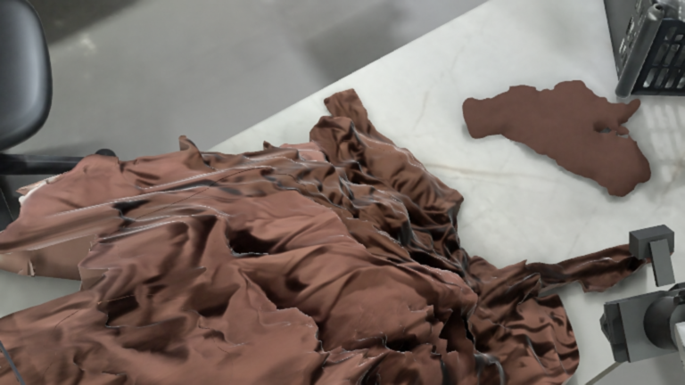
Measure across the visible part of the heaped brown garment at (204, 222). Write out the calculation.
Physical size ≈ 22.0 cm
Endpoints: (118, 248), (307, 192)
Size in pixels = sqrt((307 - 118)^2 + (248 - 192)^2) = 197 px
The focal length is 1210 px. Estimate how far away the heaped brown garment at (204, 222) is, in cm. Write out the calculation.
Distance from the camera = focal length * physical size / size in pixels = 1210 * 22.0 / 197 = 135.1 cm
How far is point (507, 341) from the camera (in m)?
1.448
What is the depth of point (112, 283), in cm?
129.8
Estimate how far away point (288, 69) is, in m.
2.850
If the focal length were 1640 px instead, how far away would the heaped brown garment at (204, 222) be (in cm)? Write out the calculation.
Distance from the camera = focal length * physical size / size in pixels = 1640 * 22.0 / 197 = 183.1 cm
